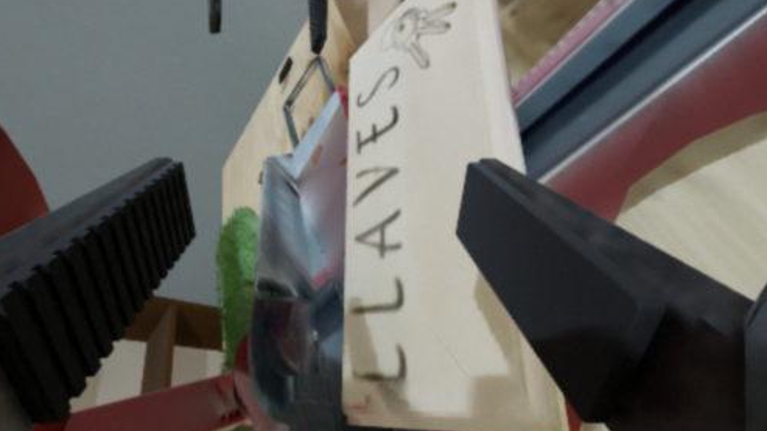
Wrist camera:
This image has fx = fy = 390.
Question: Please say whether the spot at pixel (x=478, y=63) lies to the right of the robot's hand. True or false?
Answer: true

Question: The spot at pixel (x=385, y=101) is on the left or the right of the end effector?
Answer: right

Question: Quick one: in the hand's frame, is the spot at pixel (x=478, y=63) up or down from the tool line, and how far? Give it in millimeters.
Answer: 28 millimeters up

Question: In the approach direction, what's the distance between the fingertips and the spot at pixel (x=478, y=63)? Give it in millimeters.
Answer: 127 millimeters

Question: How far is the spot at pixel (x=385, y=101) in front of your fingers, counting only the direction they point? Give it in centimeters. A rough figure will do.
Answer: 18 centimeters

